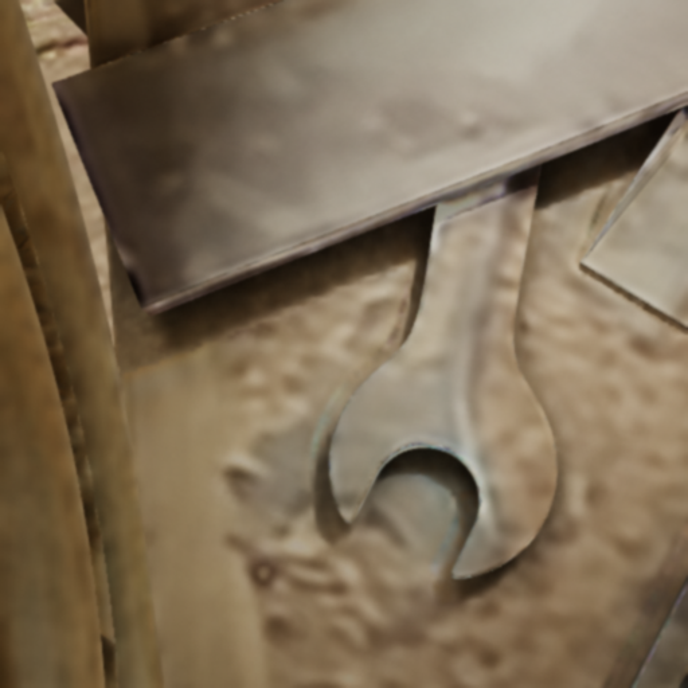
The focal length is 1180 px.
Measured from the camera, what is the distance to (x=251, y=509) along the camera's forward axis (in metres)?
0.251

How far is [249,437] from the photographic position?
0.833ft

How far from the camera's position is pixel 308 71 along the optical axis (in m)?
0.253

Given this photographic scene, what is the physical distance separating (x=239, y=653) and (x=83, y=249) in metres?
0.102

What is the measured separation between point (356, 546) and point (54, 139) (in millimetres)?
111

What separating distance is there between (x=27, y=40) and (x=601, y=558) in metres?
0.148

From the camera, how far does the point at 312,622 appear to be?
0.245 m

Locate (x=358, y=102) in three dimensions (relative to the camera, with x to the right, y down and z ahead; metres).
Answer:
(0.003, -0.051, 0.250)

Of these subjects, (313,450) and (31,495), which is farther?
(313,450)

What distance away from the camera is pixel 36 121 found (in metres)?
0.170

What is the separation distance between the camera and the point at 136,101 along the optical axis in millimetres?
256

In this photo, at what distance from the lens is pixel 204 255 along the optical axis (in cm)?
24.7

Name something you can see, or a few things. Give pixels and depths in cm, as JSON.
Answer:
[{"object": "metal spanner", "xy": [462, 413], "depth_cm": 24.2}]

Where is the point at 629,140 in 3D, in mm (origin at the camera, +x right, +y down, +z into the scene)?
(62, -44, 256)

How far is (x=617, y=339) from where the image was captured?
0.815 ft

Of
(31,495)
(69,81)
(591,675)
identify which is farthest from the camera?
(69,81)

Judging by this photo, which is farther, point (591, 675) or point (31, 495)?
point (591, 675)

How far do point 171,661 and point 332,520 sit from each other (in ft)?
0.146
